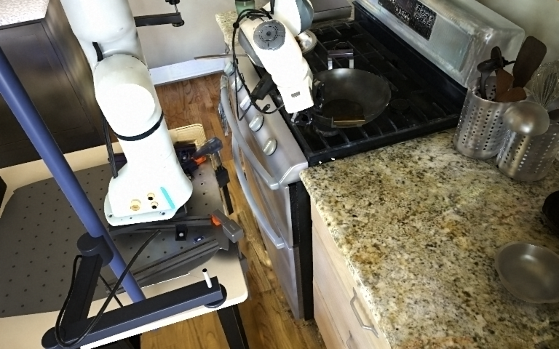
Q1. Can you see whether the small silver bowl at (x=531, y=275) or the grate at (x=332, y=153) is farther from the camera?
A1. The grate.

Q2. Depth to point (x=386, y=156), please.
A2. 1.114 m.

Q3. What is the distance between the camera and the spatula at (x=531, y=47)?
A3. 0.917 m.

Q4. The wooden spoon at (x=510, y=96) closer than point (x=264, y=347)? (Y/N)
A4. Y.

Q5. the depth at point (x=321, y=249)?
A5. 1.166 m.

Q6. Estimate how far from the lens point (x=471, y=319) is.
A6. 0.769 m.

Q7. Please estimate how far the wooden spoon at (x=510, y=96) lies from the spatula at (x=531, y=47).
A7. 0.118 m.

